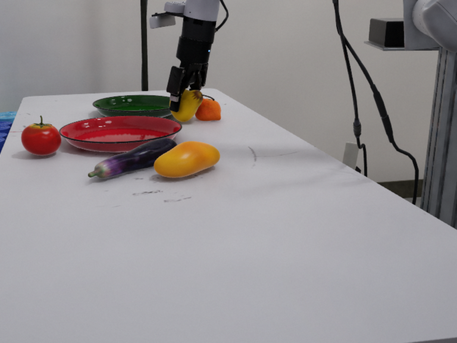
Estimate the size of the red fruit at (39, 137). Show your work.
Real span ≈ 6.8 cm
Edges: (28, 126), (54, 152)
Span in the image = √((54 - 28)² + (152 - 126)²) = 37 px
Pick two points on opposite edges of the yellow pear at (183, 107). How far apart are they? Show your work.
Real span ≈ 8.4 cm
Edges: (173, 115), (201, 93)
Span in the image = √((201 - 173)² + (115 - 93)²) = 36 px
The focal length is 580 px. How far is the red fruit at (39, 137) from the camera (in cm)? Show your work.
Distance = focal length · real span / span in the image = 580 · 6.8 / 37 = 106.6 cm
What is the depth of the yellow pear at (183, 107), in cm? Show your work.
Distance = focal length · real span / span in the image = 580 · 8.4 / 36 = 135.3 cm
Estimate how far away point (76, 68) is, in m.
2.155
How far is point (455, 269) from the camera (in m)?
0.605
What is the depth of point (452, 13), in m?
0.935
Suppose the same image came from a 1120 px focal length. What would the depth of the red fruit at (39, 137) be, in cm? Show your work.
Distance = focal length · real span / span in the image = 1120 · 6.8 / 37 = 205.8 cm
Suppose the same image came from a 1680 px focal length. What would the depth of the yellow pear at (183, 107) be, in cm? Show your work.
Distance = focal length · real span / span in the image = 1680 · 8.4 / 36 = 392.0 cm
